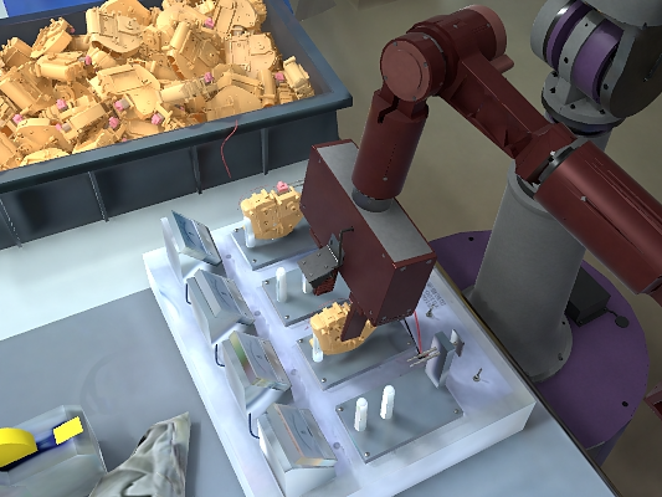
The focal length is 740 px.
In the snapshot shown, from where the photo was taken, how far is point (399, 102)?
58.0 centimetres

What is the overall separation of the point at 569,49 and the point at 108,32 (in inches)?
26.10

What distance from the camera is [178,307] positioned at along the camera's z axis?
0.890 metres

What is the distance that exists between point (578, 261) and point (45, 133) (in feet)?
2.787

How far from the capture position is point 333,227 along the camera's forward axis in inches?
27.48

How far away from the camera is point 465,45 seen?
56.2cm

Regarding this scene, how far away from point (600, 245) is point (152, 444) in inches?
20.42

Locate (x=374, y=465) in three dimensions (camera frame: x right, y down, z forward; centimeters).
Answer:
(4.5, 22.2, 76.1)

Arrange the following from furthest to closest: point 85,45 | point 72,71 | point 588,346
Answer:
point 588,346 > point 85,45 > point 72,71

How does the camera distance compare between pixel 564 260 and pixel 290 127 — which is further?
pixel 564 260

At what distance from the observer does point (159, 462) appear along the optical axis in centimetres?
78.7

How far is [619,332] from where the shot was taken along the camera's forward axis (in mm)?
1486

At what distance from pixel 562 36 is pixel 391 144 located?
51.2 centimetres

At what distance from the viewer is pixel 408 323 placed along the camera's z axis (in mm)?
881

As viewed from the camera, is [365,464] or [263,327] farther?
[263,327]

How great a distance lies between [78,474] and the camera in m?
0.768

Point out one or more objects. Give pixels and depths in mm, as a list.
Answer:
- tan subassembly (291,68): 1071 mm
- gearbox (55,39): 1137 mm
- gray plastic bin (111,173): 1019 mm

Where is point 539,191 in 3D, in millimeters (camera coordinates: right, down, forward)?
(153, -42, 540)
